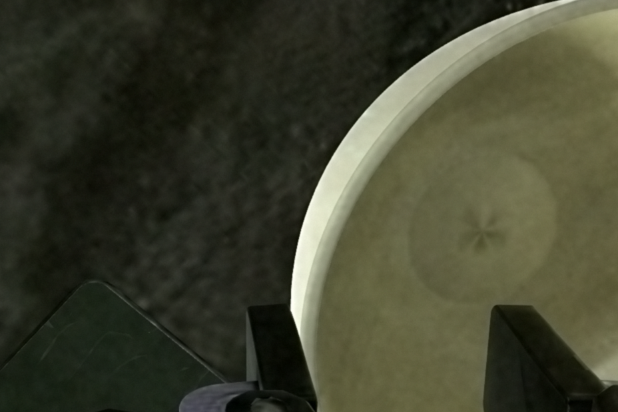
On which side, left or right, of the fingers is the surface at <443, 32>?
right
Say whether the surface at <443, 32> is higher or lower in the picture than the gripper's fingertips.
higher
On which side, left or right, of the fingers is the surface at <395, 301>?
right
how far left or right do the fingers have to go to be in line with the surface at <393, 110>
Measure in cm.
right: 0.8
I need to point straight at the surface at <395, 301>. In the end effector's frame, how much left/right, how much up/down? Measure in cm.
right: 2.5 / down: 3.2
